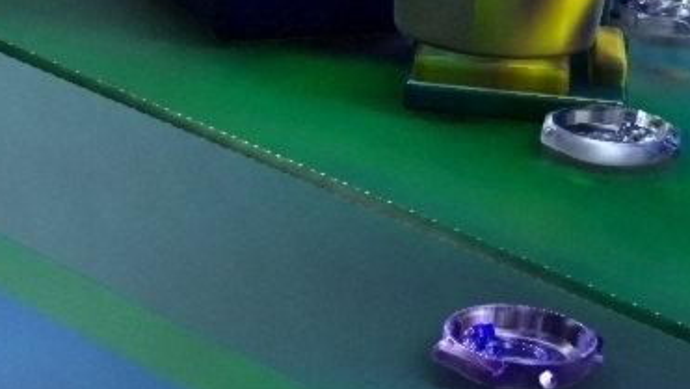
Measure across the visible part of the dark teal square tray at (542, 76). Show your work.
Physical span ≈ 8.4 cm
Edges: (403, 87), (626, 70)
Span in the image = √((626 - 403)² + (87 - 70)²) = 224 px
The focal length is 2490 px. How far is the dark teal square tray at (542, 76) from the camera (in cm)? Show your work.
Depth = focal length · physical span / span in the image = 2490 · 8.4 / 224 = 93.4 cm
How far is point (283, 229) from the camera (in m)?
0.826
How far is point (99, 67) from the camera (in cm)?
97.1
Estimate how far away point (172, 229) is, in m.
0.820
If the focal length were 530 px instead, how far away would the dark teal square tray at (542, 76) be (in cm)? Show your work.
Depth = focal length · physical span / span in the image = 530 · 8.4 / 224 = 19.9 cm
